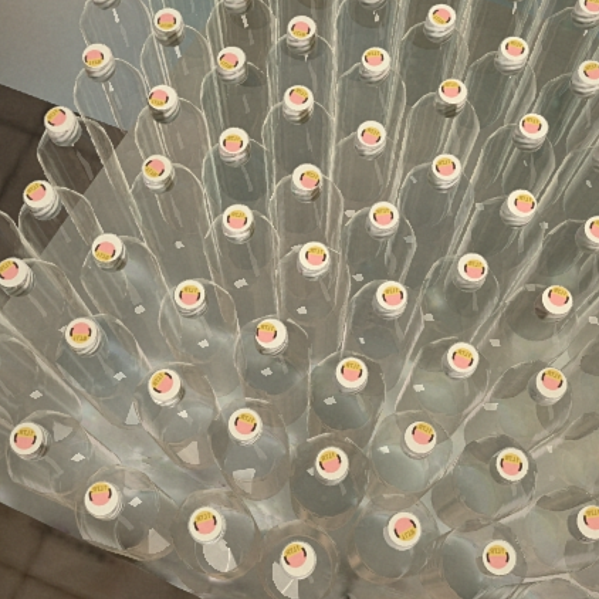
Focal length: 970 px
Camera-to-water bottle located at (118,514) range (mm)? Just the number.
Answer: 773
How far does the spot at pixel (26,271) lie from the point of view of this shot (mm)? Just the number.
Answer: 813
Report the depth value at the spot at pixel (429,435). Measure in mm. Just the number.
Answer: 783
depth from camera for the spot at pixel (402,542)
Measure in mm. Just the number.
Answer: 752
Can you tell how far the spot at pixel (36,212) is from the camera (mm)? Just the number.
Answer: 841
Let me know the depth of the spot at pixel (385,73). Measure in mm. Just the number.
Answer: 884
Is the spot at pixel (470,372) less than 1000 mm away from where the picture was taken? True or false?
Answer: True.
